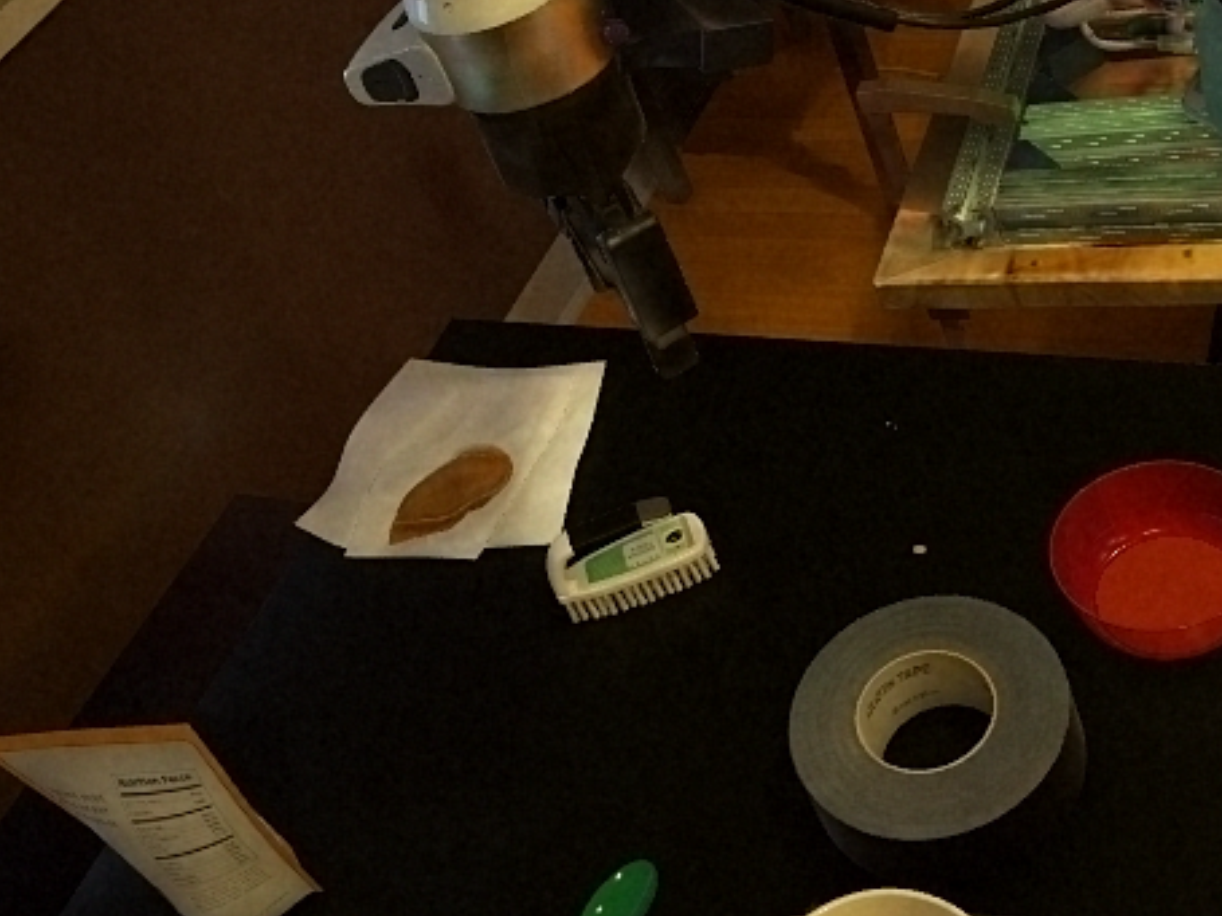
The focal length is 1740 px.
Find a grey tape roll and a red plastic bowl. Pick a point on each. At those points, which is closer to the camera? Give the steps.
Grey tape roll: at (1027, 788), depth: about 88.1 cm
Red plastic bowl: at (1164, 549), depth: about 102.0 cm
Comparison: 88.1 < 102.0
Closer: grey tape roll
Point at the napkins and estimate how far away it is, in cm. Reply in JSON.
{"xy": [487, 404], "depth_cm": 132.6}
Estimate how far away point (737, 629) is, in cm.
108.6
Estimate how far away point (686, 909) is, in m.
0.953
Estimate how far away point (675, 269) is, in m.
0.814
